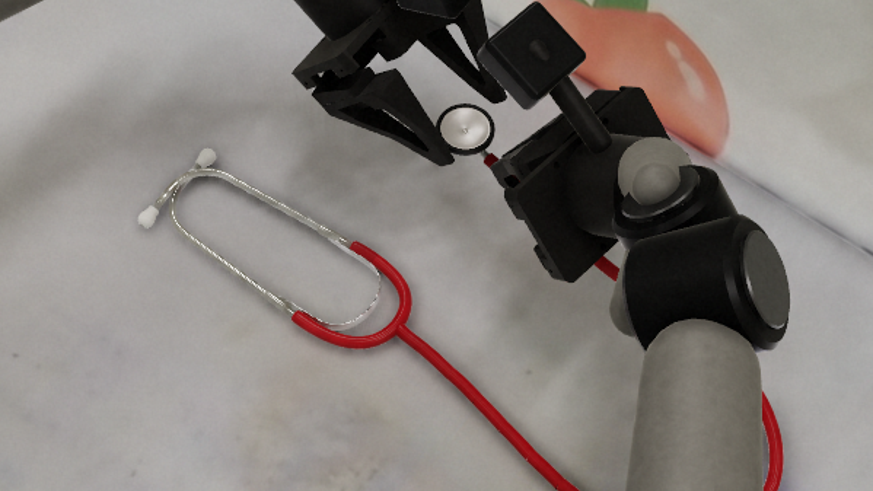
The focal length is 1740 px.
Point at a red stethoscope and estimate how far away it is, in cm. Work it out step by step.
Pixel: (209, 158)
Opposite edges: (258, 292), (307, 215)
Span in the image = √((307 − 258)² + (292 − 215)²) = 91 px
Real span ≈ 6.2 cm
Depth = focal length × real span / span in the image = 1740 × 6.2 / 91 = 118.5 cm
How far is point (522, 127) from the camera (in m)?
1.179
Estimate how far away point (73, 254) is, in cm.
114.4
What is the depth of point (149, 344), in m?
1.102
